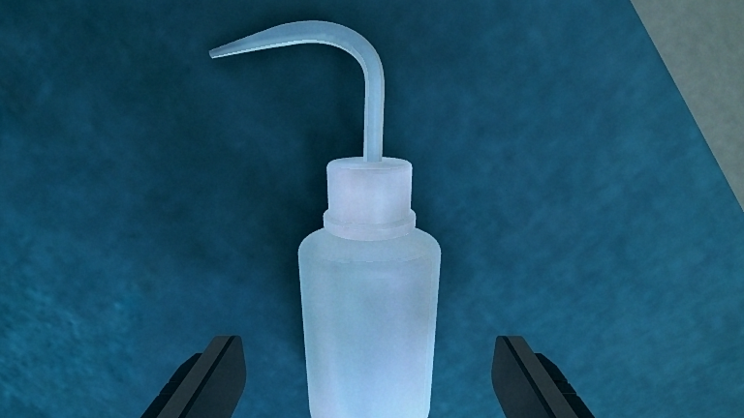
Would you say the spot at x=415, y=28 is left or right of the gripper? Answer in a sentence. Aligning the TCP with the spot at x=415, y=28 requires a shift to the right.
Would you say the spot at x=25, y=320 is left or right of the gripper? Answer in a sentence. Aligning the TCP with the spot at x=25, y=320 requires a shift to the left.
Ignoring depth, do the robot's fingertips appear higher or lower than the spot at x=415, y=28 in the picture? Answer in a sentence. The robot's fingertips are lower in the picture.
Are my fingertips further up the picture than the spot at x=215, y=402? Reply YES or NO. YES.
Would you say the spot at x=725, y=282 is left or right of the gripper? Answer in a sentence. Aligning the TCP with the spot at x=725, y=282 requires a shift to the right.
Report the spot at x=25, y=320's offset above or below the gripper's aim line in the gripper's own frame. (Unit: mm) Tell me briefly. Move 19 mm down.
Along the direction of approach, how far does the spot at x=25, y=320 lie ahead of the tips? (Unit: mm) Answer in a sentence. The forward offset of the spot at x=25, y=320 from the gripper's fingertips along the tool axis is 39 mm.
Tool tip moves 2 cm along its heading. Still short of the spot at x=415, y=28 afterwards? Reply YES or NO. YES.
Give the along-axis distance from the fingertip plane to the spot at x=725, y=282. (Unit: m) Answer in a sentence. Only counting the approach direction, the spot at x=725, y=282 is forward of the fingertip plane by 0.04 m.
